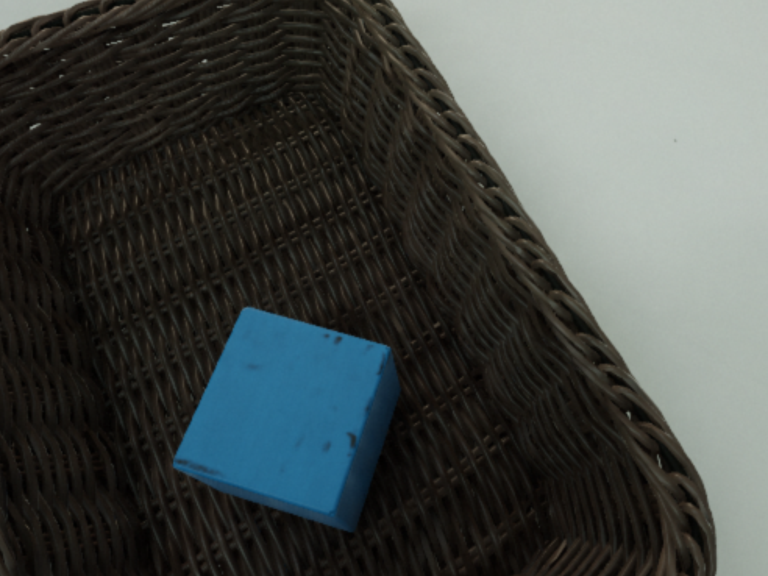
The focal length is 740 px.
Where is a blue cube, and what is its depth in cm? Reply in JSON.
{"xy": [284, 405], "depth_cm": 22.0}
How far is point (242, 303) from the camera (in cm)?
28.9
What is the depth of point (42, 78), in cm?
29.6
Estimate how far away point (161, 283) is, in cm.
29.5
